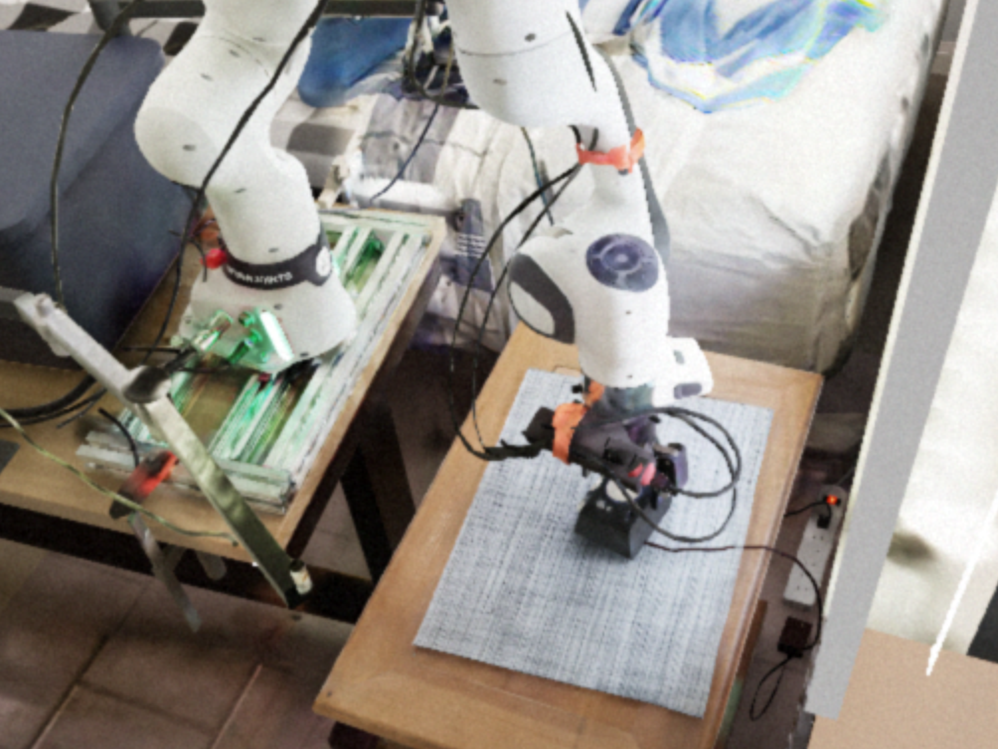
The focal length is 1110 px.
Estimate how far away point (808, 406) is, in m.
1.420
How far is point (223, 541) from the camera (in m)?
1.272
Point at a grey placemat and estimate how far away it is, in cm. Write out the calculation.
Location: (499, 599)
Edges: (455, 541), (728, 611)
Apparent size = √((728 - 455)² + (611 - 541)²) = 282 px
True size ≈ 33.1 cm
Depth = focal length · true size / apparent size = 1110 · 33.1 / 282 = 130.3 cm
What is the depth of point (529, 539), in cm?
134.1
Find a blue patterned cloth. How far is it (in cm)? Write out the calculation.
Location: (724, 28)
Edges: (644, 39), (884, 19)
Apparent size = √((884 - 644)² + (39 - 19)²) = 241 px
True size ≈ 40.2 cm
Depth = focal length · true size / apparent size = 1110 · 40.2 / 241 = 185.2 cm
